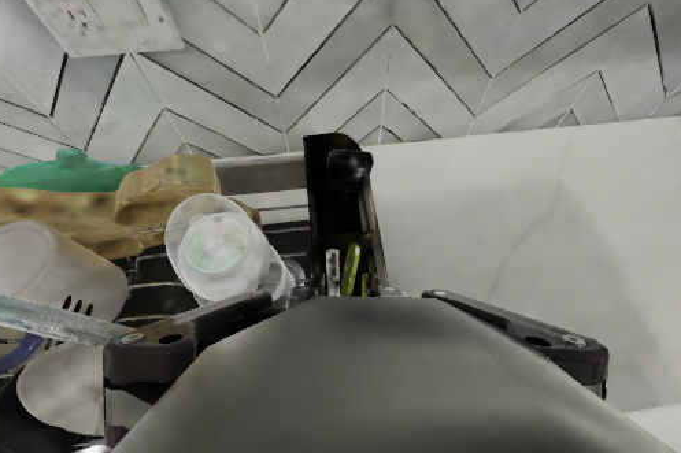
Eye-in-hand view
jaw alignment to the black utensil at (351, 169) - 10 millimeters to the right and 78 millimeters up
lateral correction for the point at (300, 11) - Left
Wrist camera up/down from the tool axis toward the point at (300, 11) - Up
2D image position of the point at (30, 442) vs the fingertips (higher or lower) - Lower
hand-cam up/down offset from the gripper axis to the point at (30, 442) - 140 millimeters down
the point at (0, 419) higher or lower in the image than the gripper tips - Lower
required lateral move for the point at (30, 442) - Left
